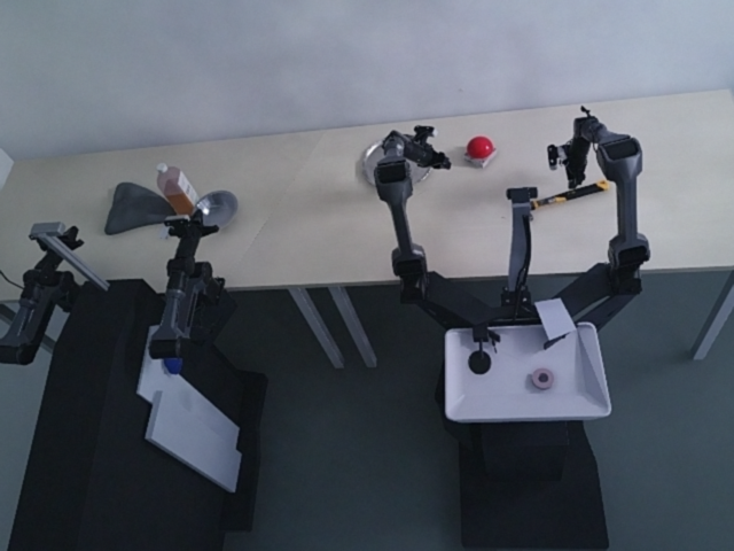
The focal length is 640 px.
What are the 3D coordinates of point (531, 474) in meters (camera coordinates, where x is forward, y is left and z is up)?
(2.212, -0.568, -0.686)

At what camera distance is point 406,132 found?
2363mm

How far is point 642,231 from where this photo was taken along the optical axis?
76.89 inches

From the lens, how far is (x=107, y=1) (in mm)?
2029

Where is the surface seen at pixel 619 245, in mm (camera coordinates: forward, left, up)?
(1707, -673, 81)

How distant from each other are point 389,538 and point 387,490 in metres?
0.172

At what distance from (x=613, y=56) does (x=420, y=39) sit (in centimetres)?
63.1

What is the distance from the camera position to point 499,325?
1.913m

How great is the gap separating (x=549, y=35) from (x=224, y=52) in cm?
107.3

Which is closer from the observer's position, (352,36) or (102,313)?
(102,313)

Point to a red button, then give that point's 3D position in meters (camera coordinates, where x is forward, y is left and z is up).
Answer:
(484,149), at (2.161, -0.396, 0.423)

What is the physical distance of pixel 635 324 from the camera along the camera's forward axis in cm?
258.9

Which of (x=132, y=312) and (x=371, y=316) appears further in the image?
(x=371, y=316)

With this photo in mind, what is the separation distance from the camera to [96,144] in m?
2.608

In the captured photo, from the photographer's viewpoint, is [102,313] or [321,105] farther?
[321,105]

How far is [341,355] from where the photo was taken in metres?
2.710

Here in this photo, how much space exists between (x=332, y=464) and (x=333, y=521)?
21.7cm

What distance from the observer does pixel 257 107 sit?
2.379m
